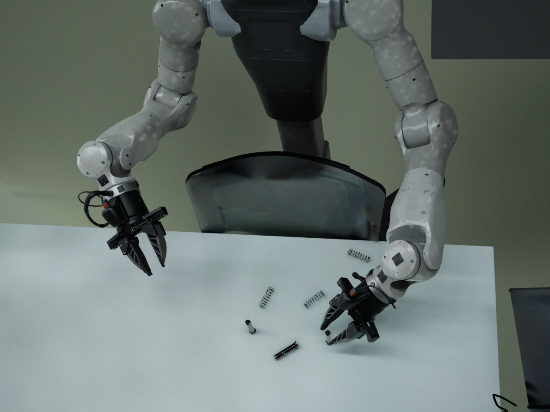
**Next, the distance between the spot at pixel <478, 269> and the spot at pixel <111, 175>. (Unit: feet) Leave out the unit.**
2.7

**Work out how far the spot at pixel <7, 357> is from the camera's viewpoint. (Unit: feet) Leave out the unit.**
4.9

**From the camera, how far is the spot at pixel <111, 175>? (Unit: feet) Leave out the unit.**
4.2

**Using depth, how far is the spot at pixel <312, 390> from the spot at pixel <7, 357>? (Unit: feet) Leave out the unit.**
2.4

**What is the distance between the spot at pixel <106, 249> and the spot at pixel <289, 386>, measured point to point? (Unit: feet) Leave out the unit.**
1.9

